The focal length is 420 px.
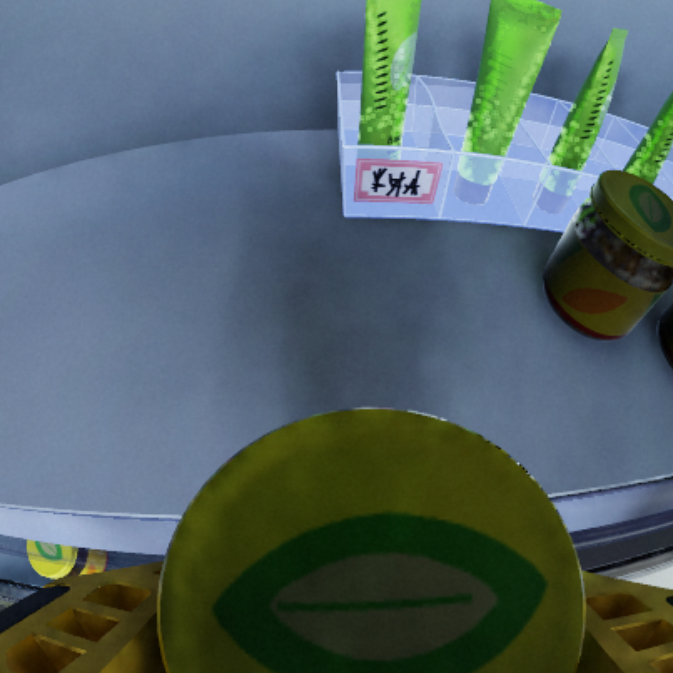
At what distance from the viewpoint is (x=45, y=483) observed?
0.546 feet

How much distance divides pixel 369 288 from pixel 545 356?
0.10 metres

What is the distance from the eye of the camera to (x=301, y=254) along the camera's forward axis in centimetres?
24.8

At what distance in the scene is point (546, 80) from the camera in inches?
11.27

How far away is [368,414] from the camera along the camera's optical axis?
0.214 feet

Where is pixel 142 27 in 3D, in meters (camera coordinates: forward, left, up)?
(0.241, 0.147, 0.240)

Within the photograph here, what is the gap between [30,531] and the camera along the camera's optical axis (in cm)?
16.7

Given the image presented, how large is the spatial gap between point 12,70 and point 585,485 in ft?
1.65

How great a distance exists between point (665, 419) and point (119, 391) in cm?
30.2

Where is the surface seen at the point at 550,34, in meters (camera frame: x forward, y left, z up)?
(0.165, -0.107, 0.165)

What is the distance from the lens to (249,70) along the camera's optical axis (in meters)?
0.29

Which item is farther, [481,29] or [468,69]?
[468,69]

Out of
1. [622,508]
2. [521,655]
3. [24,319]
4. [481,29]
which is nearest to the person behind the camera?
[521,655]

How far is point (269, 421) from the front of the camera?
0.616ft

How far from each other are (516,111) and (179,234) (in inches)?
8.69

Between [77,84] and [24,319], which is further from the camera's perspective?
[77,84]

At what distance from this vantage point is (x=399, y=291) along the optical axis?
23.3cm

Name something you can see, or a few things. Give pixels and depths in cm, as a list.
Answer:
- green tube (531, 22): 16.7 cm
